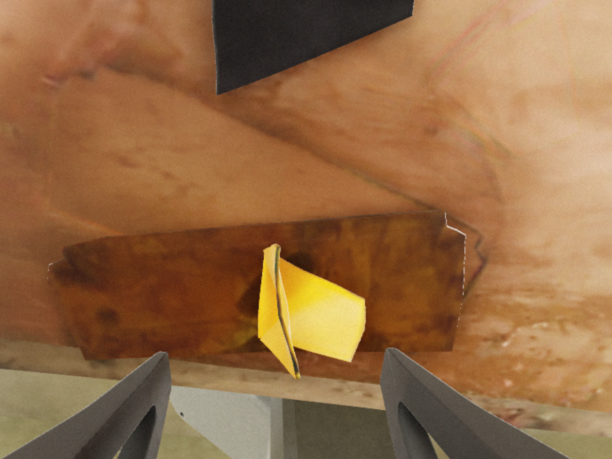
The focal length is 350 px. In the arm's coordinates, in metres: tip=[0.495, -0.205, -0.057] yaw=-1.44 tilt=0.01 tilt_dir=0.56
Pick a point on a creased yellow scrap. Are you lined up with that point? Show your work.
Creased yellow scrap: at (285, 287)
Where the gripper would land: (274, 300)
Gap right in the image ≈ 0.005 m
Gap up in the image ≈ 0.005 m
Image right, in the arm's axes = (cos(yaw), sin(yaw)) = (cos(-1.44), sin(-1.44)) = (0.130, -0.991)
Image up, in the arm's axes = (-sin(yaw), cos(yaw)) = (0.991, 0.130)
Move = gap right × image right + gap up × image up = 0.005 × (0.130, -0.991) + 0.005 × (0.991, 0.130) = (0.006, -0.004) m
Goal = tip + move = (0.495, -0.205) + (0.006, -0.004) = (0.501, -0.209) m
Distance to move = √(0.006² + (-0.004)²) = 0.007 m
Lined up (within 0.02 m)? 0.007 < 0.02, so yes
